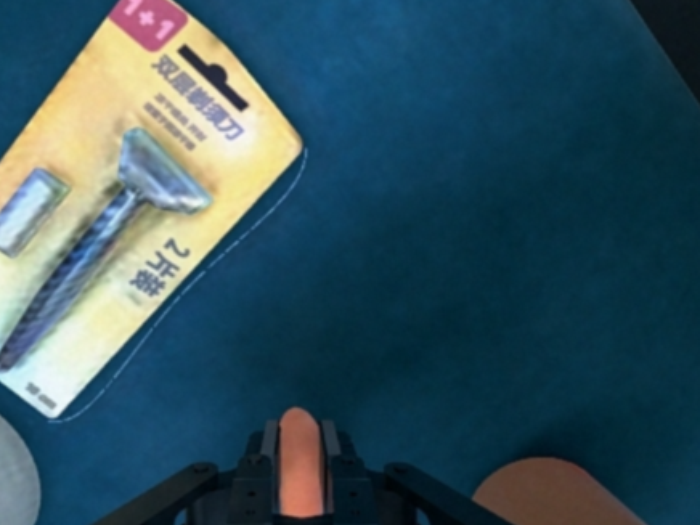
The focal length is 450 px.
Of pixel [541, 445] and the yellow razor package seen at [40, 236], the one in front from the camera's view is the yellow razor package seen at [40, 236].
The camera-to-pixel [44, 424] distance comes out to 21.8 centimeters.
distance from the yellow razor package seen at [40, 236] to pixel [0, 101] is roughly 6.2 centimeters
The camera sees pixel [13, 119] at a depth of 18.8 centimeters.
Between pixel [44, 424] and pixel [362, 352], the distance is 17.0 centimeters.
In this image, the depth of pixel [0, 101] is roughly 18.6 centimeters.
